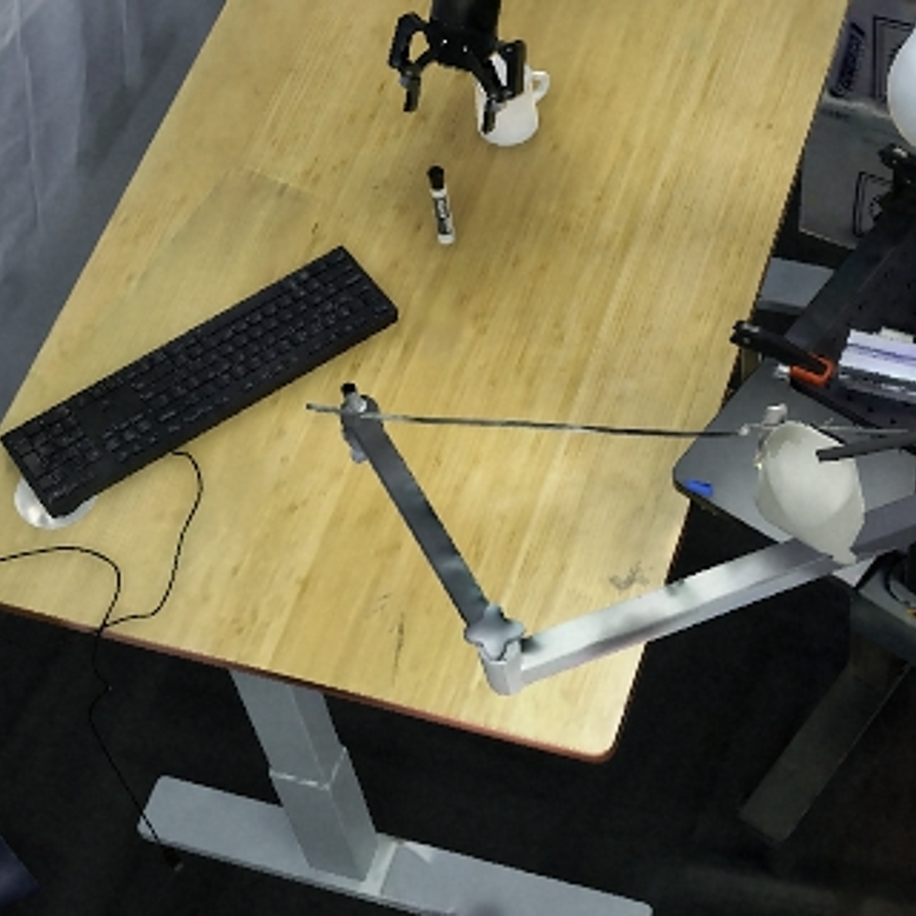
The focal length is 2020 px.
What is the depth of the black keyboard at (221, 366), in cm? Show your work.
Real size ≈ 43.7 cm
Edges: (26, 478), (372, 280)
Apparent size = √((372 − 26)² + (478 − 280)²) = 399 px
Depth = focal length × real size ÷ apparent size = 2020 × 43.7 ÷ 399 = 221.2 cm
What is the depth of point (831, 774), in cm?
265.5
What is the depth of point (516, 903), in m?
2.618
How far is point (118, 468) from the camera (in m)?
2.155
